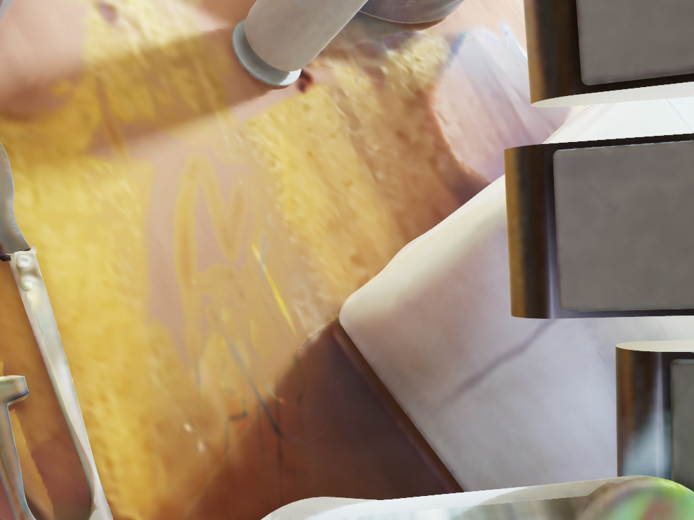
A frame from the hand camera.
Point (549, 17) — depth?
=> The camera is 13.2 cm from point (549, 17).
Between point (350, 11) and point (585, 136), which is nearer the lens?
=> Point (585, 136), I think.
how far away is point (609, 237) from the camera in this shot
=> 13.1 cm, roughly.
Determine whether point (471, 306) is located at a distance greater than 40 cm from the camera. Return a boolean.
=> False
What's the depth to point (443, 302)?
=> About 21.1 cm.
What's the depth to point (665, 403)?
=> Approximately 14.4 cm.
